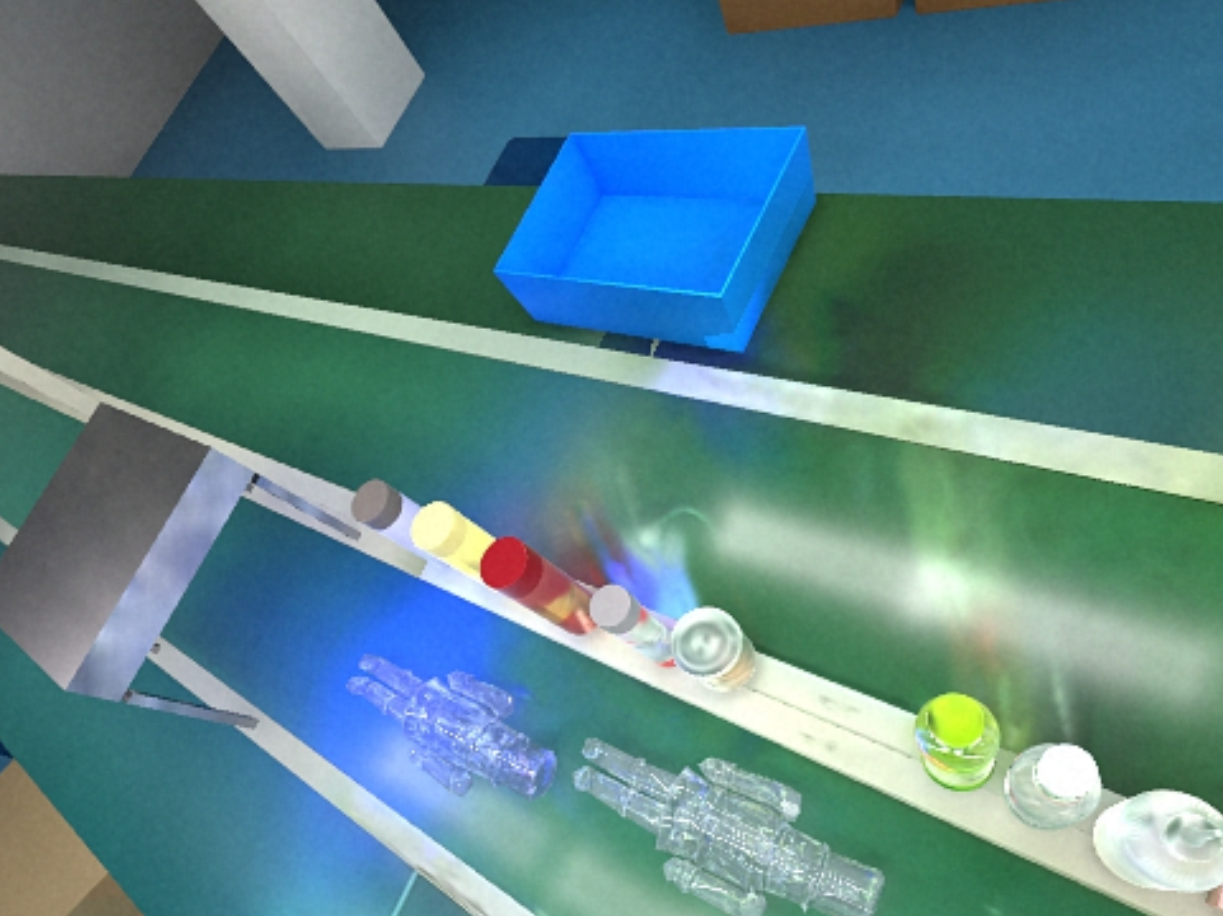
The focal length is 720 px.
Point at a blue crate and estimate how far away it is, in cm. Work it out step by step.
Location: (629, 253)
Opposite edges: (531, 203), (795, 243)
Apparent size = √((795 − 531)² + (243 − 203)²) = 267 px
Physical size ≈ 41.4 cm
Distance from the camera = focal length × physical size ÷ apparent size = 720 × 41.4 ÷ 267 = 111.6 cm
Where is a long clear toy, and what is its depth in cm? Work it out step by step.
Location: (703, 815)
Opposite edges: (572, 774), (879, 900)
Apparent size = √((879 − 572)² + (900 − 774)²) = 332 px
Physical size ≈ 32.4 cm
Distance from the camera = focal length × physical size ÷ apparent size = 720 × 32.4 ÷ 332 = 70.3 cm
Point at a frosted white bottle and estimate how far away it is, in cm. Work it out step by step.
Location: (1135, 840)
Opposite edges: (1162, 890), (1170, 791)
Apparent size = √((1170 − 1162)² + (890 − 791)²) = 99 px
Physical size ≈ 6.9 cm
Distance from the camera = focal length × physical size ÷ apparent size = 720 × 6.9 ÷ 99 = 50.2 cm
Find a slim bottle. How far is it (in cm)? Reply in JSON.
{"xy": [624, 622], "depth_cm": 71.8}
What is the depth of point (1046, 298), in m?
0.832
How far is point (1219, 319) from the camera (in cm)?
74.6
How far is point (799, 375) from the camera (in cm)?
93.7
